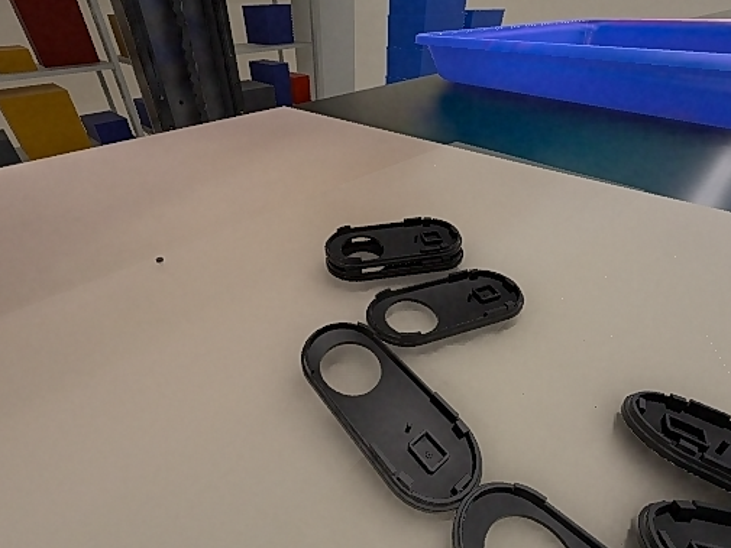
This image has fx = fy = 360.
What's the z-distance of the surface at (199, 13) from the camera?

50.4 cm.

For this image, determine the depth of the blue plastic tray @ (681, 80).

17.1 cm.

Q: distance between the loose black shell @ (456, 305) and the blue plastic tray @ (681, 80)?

18.4 cm.

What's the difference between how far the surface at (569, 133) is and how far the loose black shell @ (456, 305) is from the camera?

10.2 cm.

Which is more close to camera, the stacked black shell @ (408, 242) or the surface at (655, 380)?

The surface at (655, 380).

